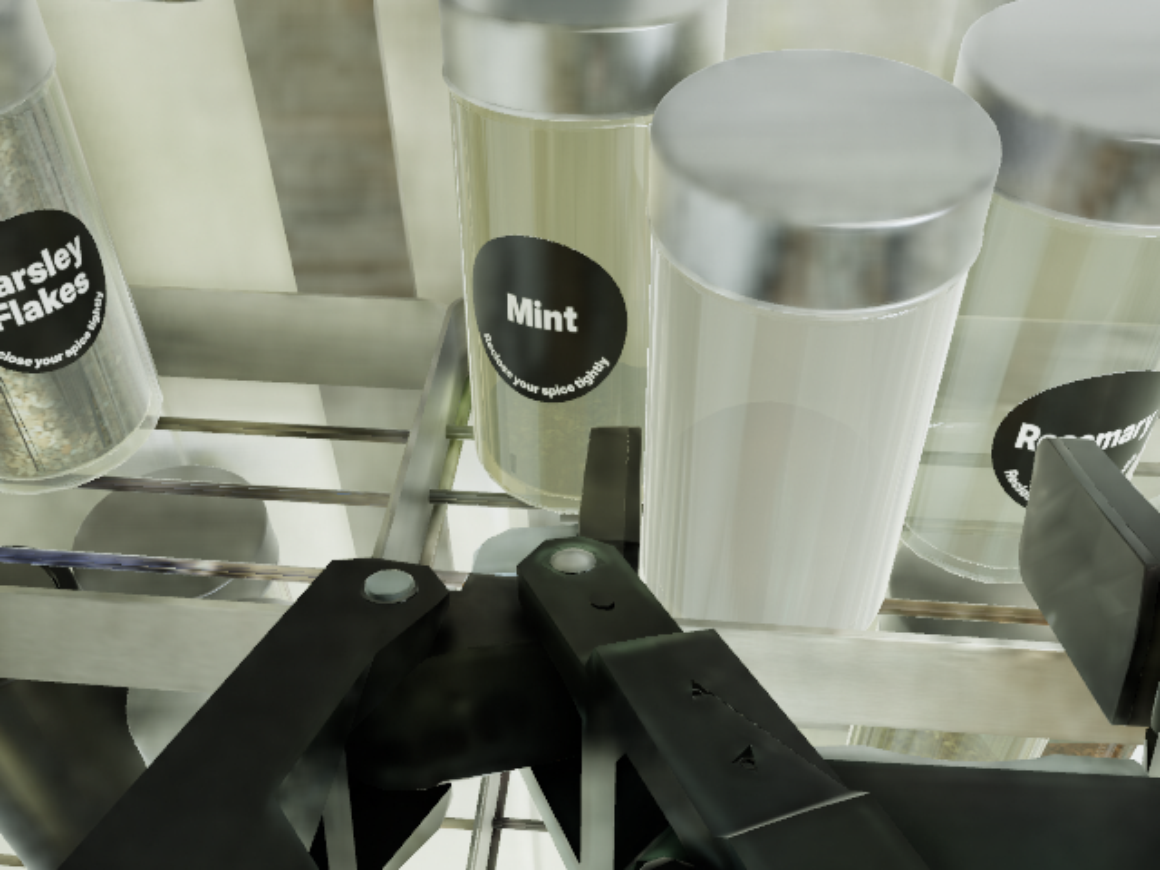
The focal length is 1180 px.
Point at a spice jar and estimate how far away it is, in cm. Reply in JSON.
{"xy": [812, 354], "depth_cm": 14.9}
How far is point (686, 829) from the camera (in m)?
0.084
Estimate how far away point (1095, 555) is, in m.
0.143
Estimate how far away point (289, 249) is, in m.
0.245
